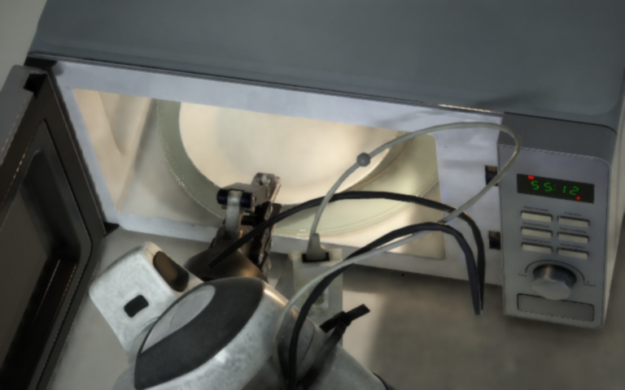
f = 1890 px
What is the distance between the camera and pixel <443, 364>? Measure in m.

around 1.51 m

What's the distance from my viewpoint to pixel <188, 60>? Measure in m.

around 1.38 m

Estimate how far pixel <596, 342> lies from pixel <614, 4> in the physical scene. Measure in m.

around 0.29 m

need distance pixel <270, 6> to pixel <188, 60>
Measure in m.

around 0.07 m

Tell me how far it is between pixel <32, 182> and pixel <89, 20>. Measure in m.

around 0.14 m

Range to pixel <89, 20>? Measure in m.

around 1.41 m

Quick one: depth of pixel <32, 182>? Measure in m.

around 1.45 m

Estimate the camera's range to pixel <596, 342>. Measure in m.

around 1.50 m

